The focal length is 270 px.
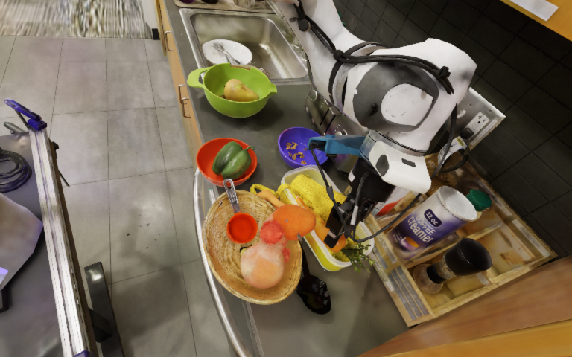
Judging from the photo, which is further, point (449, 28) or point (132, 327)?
point (132, 327)

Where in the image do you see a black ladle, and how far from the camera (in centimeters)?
[308, 294], 52.4 centimeters

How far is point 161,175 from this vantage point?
63.77 inches

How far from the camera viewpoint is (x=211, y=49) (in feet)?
3.972

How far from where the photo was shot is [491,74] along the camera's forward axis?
2.012 ft

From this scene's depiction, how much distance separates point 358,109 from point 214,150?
0.447 m

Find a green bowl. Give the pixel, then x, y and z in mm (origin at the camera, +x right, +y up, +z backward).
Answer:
(261, 84), at (-76, 288, -825)

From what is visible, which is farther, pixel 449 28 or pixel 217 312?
pixel 449 28

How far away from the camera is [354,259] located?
0.499 m

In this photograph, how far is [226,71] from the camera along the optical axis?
0.812 m

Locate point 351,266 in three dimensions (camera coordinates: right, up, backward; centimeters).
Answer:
(14.2, -19.1, -58.2)

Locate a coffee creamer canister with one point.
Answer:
[432, 215]

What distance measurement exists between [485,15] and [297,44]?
68.5cm

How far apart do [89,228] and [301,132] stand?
1.235 meters

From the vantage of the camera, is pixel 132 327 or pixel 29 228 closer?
pixel 29 228

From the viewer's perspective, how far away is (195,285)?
1.287 meters

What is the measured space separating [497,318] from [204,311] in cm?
122.2

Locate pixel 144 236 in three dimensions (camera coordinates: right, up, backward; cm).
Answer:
(-72.5, -29.5, -137.9)

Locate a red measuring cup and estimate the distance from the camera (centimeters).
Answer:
(243, 233), 55.9 centimeters

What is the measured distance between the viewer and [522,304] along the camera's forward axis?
0.273 meters

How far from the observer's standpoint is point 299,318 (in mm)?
497
